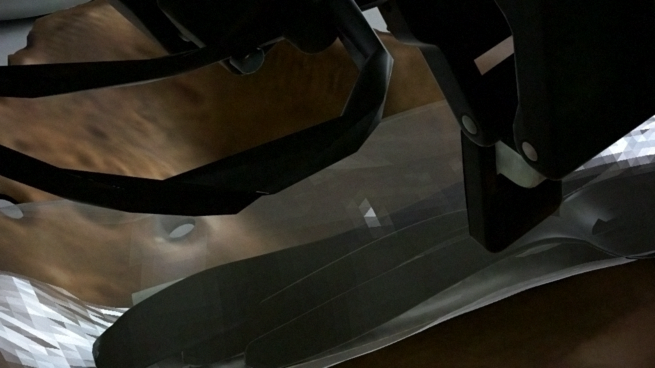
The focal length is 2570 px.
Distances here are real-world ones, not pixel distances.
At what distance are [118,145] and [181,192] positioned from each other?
0.994ft

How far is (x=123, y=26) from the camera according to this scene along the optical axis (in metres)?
0.66

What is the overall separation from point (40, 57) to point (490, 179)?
16.0cm

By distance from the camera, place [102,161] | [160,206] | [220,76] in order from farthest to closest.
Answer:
[220,76]
[102,161]
[160,206]

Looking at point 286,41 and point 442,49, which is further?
point 286,41

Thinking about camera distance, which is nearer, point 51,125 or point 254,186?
point 254,186

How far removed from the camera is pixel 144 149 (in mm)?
633

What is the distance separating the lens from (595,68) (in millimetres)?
477

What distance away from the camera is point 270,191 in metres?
0.33

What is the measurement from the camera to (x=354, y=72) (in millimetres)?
651

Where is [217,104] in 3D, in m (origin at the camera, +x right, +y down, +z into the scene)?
(-0.028, -0.020, 0.656)

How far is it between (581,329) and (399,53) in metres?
0.09

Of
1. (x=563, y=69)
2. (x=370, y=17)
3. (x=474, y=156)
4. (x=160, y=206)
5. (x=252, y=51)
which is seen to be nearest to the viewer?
(x=160, y=206)

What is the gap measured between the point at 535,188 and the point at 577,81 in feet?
0.21

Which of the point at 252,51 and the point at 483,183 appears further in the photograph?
the point at 483,183

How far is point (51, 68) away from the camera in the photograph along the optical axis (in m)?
0.36

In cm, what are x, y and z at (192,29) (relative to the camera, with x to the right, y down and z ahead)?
(-1.9, -2.2, 36.4)

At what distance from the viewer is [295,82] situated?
2.145ft

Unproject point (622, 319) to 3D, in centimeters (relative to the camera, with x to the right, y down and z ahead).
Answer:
(7.2, 3.3, 63.0)

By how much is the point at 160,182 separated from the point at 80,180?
0.01 m

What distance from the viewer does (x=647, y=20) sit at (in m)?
0.48

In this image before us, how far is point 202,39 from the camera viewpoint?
36.3cm

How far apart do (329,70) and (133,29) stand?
5.3cm
